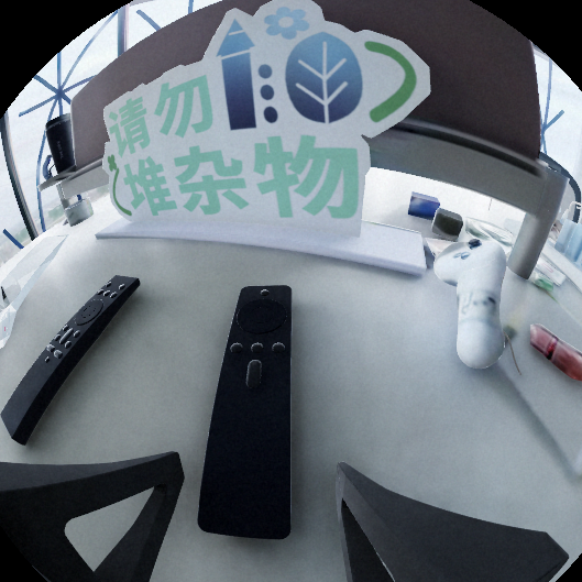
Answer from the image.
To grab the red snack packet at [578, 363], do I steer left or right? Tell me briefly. Right, I think.
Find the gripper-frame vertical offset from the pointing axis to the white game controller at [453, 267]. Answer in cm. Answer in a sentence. It's 9.6 centimetres up.
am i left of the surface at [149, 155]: no
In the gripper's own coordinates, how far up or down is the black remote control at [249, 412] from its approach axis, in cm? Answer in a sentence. It's 1.6 centimetres up in the gripper's frame.
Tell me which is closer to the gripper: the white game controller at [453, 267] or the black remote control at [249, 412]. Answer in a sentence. Closer one's the black remote control.
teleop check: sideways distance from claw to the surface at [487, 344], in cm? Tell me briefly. Just about 12.3 centimetres to the right.
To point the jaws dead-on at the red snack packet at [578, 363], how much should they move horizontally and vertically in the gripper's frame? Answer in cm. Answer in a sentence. Move the gripper 25.3 centimetres to the right and 2.0 centimetres up.
